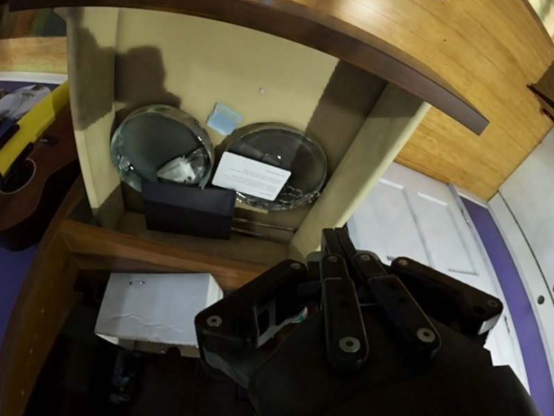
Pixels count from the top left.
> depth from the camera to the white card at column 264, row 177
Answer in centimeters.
About 33 centimeters from the camera.
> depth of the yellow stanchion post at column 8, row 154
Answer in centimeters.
About 28 centimeters from the camera.
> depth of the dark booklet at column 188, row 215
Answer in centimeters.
About 35 centimeters from the camera.
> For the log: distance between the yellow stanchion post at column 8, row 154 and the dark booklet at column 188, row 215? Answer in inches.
Approximately 14 inches.
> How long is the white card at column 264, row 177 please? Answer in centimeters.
That's around 8 centimeters.
